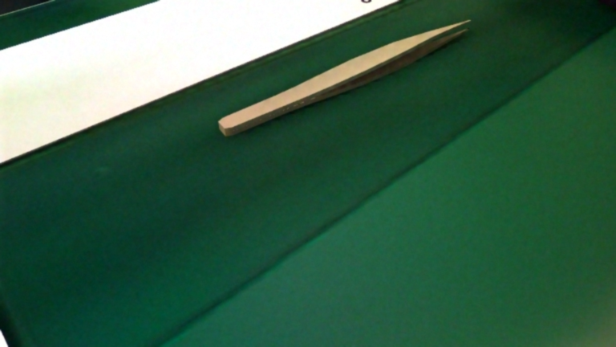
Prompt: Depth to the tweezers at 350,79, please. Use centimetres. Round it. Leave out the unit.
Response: 21

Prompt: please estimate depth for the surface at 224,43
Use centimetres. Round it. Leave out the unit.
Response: 24

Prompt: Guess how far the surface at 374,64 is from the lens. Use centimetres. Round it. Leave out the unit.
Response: 22

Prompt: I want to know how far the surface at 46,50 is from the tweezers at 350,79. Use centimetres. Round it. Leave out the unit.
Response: 13

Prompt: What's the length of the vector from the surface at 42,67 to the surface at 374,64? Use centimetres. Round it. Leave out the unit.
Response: 14

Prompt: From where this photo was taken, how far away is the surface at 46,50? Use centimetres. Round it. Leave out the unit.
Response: 24

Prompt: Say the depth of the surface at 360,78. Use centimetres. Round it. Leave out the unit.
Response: 22

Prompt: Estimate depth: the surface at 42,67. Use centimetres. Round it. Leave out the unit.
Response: 23

